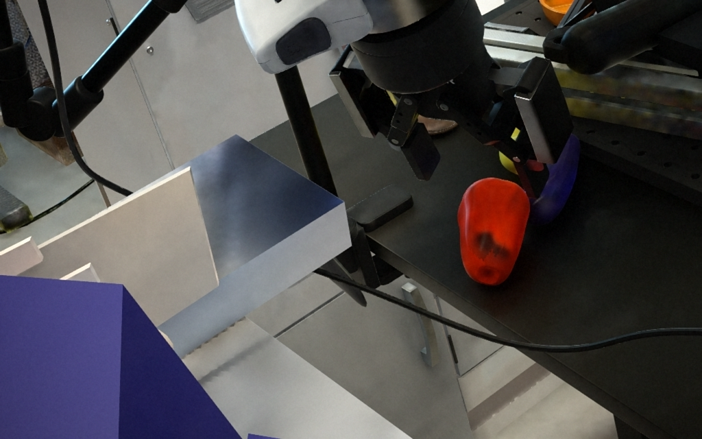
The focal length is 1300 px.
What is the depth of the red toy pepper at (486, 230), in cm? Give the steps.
Actual size ≈ 4.4 cm
Endpoints: (458, 223), (522, 239)
Size in pixels = √((522 - 458)² + (239 - 223)²) = 66 px
Distance = focal length × actual size / size in pixels = 1300 × 4.4 / 66 = 86.7 cm
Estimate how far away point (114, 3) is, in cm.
123.4
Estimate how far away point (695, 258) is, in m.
0.809
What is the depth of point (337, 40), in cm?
69.6
